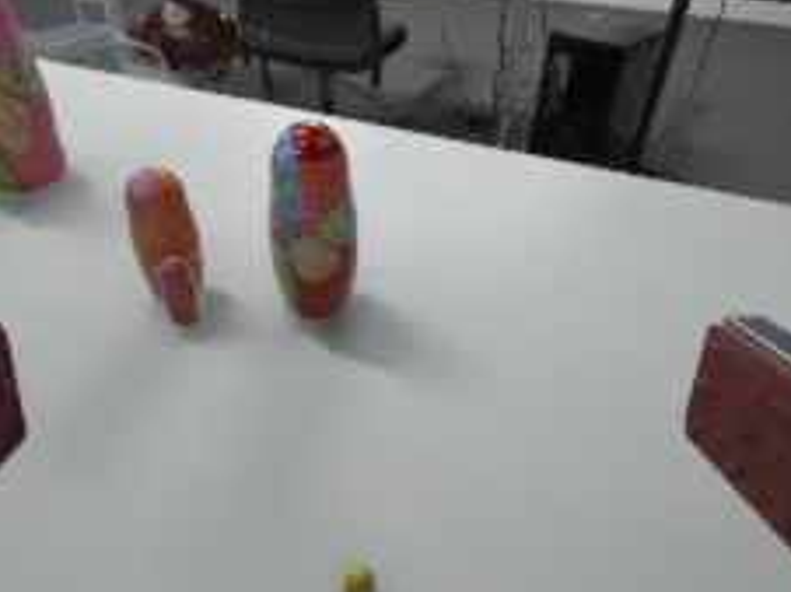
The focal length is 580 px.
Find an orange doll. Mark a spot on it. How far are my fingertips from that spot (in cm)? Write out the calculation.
Where the fingertips would meet: at (362, 381), depth ≈ 7.5 cm
Orange doll: at (155, 194), depth ≈ 34.0 cm
Forward = object depth − fingertip depth = 34.0 − 7.5 = 26.5 cm
Right of the fingertips ≈ -13.2 cm
Down from the fingertips ≈ -7.0 cm
Distance = √(forward² + right² + down²) = √(26.5² + (-13.2)² + (-7.0)²) = 30.4 cm
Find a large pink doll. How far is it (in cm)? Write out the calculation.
Pixel: (12, 173)
Opposite edges: (2, 119), (15, 195)
Apparent size = √((15 − 2)² + (195 − 119)²) = 77 px
Physical size ≈ 6.4 cm
Distance = focal length × physical size ÷ apparent size = 580 × 6.4 ÷ 77 = 48.2 cm
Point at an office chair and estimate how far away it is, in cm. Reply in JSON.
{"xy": [302, 22], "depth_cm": 165.8}
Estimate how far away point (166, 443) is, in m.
0.303
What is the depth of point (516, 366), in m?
0.354
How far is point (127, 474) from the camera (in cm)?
28.7
